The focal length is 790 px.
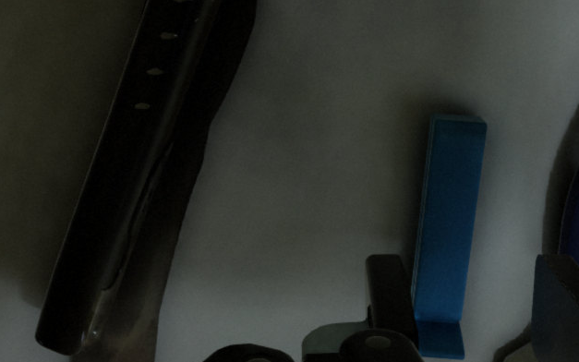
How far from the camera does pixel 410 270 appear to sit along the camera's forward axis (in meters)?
0.22

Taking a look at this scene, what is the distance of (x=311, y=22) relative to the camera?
0.20m

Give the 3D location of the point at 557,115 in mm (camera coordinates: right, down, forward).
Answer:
(69, -17, 202)

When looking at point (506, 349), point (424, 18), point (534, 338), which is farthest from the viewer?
point (506, 349)

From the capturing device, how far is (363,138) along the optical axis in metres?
0.21

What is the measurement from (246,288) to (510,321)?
7.4cm

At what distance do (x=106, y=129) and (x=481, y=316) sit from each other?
11.4 cm

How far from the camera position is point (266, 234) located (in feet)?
0.70

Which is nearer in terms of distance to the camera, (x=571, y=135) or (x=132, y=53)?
(x=132, y=53)

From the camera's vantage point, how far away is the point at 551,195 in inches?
8.21

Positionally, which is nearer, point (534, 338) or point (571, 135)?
point (534, 338)

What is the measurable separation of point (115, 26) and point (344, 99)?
0.06 metres

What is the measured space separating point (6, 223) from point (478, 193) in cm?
12.8

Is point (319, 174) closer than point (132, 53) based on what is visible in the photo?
No

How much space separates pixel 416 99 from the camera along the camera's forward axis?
20.2cm

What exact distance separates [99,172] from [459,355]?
10.2cm

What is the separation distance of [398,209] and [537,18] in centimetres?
6.1

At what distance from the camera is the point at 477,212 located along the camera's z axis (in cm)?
21.1

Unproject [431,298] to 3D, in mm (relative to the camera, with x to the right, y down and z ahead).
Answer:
(38, 31, 209)

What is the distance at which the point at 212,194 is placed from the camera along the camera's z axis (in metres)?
0.21

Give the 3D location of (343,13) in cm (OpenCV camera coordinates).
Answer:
(1.4, -4.2, 19.6)

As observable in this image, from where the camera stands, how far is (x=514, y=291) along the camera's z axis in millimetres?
217

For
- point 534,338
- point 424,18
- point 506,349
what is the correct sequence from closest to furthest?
point 534,338 → point 424,18 → point 506,349
